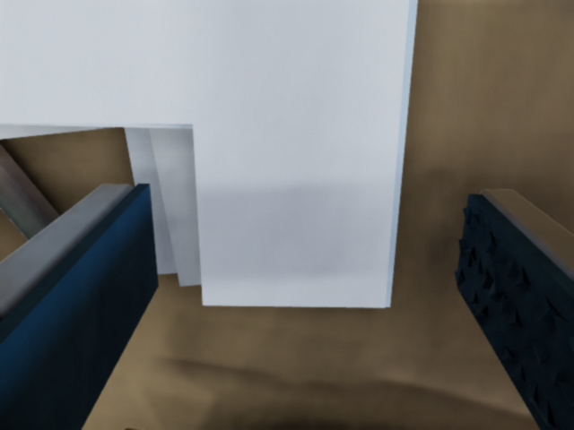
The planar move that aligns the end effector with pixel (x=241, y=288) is 0.013 metres left and 0.015 metres down.
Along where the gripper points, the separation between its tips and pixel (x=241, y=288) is 0.009 metres.
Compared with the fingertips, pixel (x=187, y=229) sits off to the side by 0.026 metres left.
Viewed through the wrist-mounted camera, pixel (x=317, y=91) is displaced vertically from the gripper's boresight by 0.025 metres up.
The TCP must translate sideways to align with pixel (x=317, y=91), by 0.002 metres right.
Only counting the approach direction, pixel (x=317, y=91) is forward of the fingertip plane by 0.009 metres.
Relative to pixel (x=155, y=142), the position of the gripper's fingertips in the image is lower.
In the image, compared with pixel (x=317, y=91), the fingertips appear lower.
